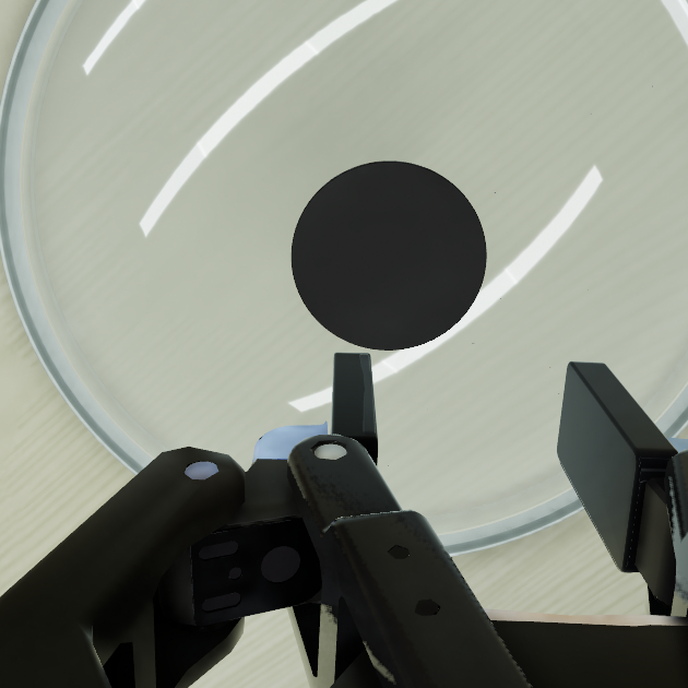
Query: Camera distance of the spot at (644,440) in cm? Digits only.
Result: 13.5
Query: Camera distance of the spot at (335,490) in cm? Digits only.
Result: 11.2
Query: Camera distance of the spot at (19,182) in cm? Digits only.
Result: 29.8
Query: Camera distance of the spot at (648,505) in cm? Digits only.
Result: 13.2
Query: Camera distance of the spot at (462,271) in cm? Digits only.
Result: 25.2
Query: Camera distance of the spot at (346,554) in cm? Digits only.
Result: 9.5
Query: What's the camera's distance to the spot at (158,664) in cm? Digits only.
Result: 11.4
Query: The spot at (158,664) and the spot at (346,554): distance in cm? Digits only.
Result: 3.6
